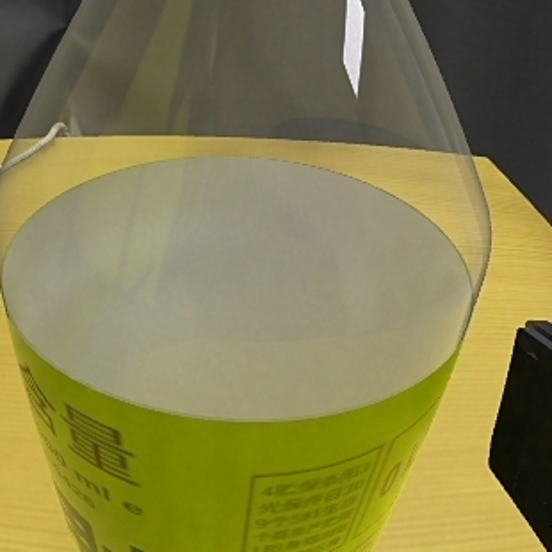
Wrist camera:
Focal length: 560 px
the water bottle located at (x=187, y=337) depth from viewpoint:
4.4 cm.
the spot at pixel (x=109, y=463) camera depth:
5.6 cm.
the spot at pixel (x=545, y=333) or the spot at pixel (x=18, y=508) in front:
The spot at pixel (x=545, y=333).
the spot at pixel (x=214, y=426) observed depth:
4.9 cm.
camera-to-spot at pixel (x=323, y=488) distance:
5.7 cm.
the spot at pixel (x=529, y=444) depth:
7.2 cm.
the spot at pixel (x=510, y=446) z-depth:
7.7 cm.
